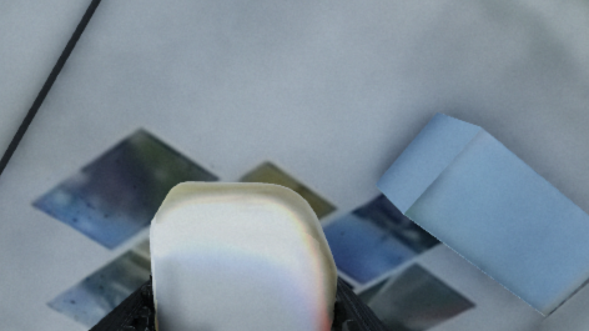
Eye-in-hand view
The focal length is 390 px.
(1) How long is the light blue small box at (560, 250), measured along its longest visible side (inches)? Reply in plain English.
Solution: A ruler laid along the light blue small box at (560, 250) would read about 2.8 inches.
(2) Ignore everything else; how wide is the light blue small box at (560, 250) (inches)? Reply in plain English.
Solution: A grasp on the light blue small box at (560, 250) requires a jaw opening of about 1.3 inches.
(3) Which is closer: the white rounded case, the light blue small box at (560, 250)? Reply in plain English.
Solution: Checking the white rounded case against the light blue small box at (560, 250), the one with less depth is the white rounded case.
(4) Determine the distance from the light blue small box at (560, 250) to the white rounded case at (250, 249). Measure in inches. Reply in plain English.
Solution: The light blue small box at (560, 250) and the white rounded case at (250, 249) sit about 4.4 inches from each other.
